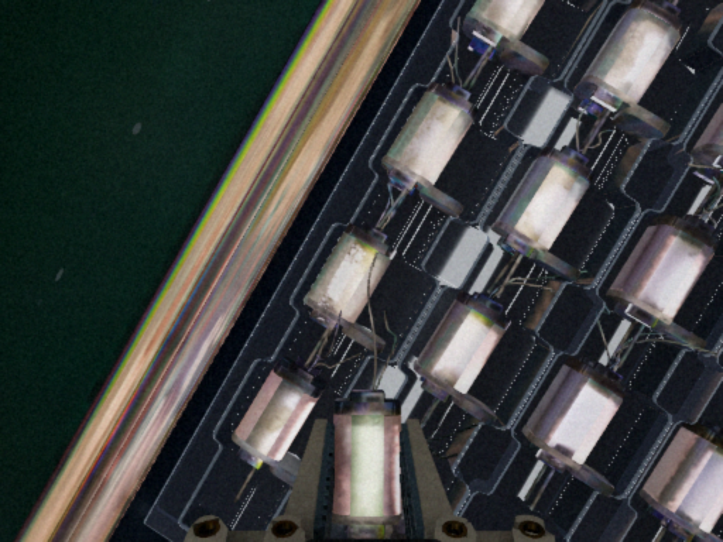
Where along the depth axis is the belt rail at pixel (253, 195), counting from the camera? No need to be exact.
about 25 cm
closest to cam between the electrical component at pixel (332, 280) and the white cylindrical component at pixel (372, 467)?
the white cylindrical component
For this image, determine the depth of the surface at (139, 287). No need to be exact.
about 26 cm
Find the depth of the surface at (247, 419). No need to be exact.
about 23 cm
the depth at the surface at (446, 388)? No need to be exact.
about 22 cm
